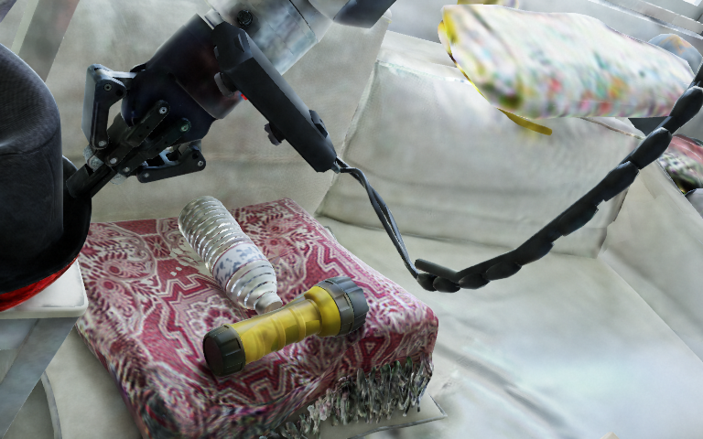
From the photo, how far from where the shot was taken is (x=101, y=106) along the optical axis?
0.46 m

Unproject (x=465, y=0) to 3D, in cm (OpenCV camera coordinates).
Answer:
(21.8, -41.8, 118.2)

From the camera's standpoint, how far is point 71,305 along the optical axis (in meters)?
0.50

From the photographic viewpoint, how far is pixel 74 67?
2.447ft

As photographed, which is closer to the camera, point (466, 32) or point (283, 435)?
point (283, 435)

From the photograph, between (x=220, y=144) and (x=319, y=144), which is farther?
(x=220, y=144)

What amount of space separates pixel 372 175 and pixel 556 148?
420 millimetres

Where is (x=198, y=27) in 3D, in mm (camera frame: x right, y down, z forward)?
(-117, -146, 472)

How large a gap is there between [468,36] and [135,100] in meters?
0.68

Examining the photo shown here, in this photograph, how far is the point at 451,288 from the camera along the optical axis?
410 millimetres

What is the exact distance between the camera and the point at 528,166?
1292mm

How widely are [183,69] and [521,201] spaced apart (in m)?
1.00

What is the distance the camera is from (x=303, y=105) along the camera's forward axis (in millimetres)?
482

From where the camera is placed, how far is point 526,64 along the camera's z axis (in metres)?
1.04

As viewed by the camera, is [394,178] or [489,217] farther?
[489,217]

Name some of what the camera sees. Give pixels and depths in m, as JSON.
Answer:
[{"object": "clear plastic bottle", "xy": [235, 277], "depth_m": 0.767}]

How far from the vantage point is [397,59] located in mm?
1087

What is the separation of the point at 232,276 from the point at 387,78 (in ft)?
1.61
